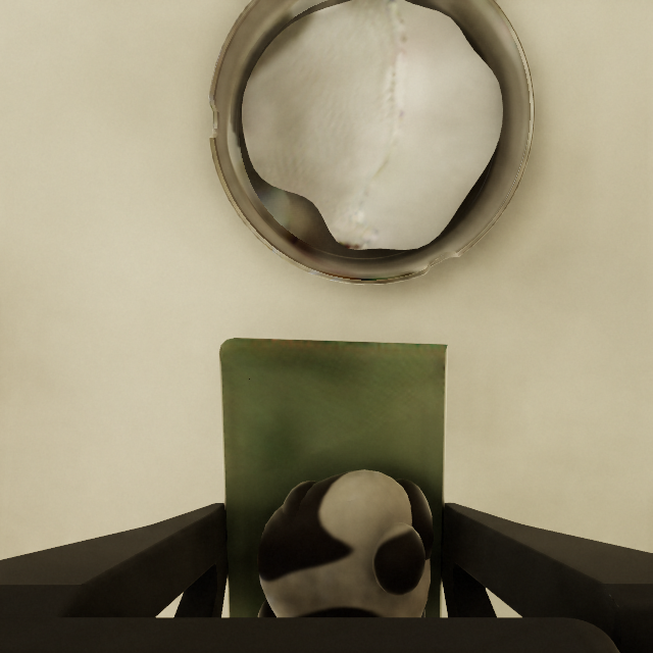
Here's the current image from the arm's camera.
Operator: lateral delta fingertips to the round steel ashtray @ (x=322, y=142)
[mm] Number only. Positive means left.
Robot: 3
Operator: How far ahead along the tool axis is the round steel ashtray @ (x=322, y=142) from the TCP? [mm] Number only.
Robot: 65
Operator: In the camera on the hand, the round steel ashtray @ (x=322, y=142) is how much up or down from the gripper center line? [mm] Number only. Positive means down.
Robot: -83
